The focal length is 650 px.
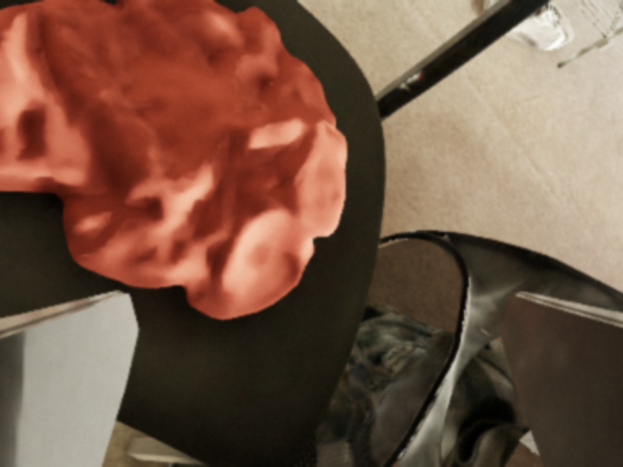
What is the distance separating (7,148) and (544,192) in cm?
132.8

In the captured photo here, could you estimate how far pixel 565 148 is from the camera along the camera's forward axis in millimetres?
1609

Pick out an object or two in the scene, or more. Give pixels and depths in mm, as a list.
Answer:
- shoe rack [588, 49]: 1604 mm

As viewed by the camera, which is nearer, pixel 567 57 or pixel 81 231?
pixel 81 231

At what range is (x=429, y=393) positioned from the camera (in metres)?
0.509

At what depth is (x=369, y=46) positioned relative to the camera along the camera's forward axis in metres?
1.368

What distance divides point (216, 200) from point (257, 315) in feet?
0.466

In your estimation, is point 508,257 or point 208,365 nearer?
point 208,365

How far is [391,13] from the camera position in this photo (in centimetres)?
142.9

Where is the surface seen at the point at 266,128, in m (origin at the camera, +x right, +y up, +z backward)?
(-0.030, 0.070, -0.434)

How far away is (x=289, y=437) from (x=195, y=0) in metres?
0.367

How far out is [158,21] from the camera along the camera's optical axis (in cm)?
50.5

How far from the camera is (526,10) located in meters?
0.602

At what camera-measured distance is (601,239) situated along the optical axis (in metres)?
1.583

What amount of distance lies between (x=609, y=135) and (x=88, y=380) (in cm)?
183.2

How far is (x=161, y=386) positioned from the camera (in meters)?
0.494

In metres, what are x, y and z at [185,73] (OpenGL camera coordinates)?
(-0.094, 0.120, -0.483)

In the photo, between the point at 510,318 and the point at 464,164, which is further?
the point at 464,164
